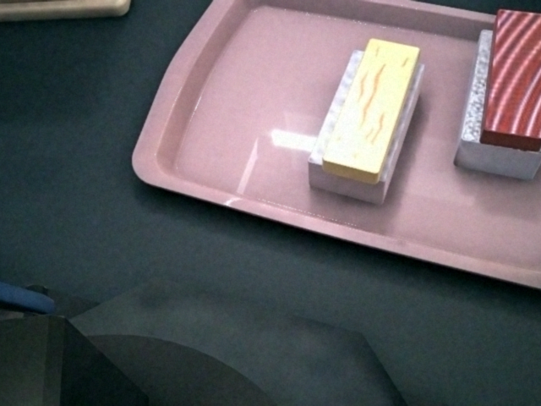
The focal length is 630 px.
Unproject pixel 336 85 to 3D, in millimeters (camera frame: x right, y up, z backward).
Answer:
(35, 62, -331)

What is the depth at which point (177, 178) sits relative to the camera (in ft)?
1.00

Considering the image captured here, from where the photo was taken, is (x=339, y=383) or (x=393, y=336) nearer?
(x=339, y=383)

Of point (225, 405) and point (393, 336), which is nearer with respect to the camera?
point (225, 405)

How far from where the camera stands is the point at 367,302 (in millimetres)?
271

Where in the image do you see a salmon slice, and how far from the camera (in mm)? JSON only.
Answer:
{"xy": [527, 95], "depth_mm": 279}

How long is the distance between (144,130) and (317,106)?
3.52 inches

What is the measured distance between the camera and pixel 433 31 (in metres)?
0.34

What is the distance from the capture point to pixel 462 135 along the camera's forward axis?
28.2 cm

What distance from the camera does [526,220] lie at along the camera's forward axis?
11.11 inches

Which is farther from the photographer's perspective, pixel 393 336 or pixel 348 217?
pixel 348 217

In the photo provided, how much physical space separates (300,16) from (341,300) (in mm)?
173

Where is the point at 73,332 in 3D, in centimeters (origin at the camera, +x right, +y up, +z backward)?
(-3.4, -2.2, -10.8)

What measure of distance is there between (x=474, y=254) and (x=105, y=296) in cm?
16.5

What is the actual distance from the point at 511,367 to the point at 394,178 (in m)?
0.10

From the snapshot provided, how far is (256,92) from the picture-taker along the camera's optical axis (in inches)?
13.09

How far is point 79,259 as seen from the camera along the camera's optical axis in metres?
0.29

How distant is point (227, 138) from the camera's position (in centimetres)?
31.8
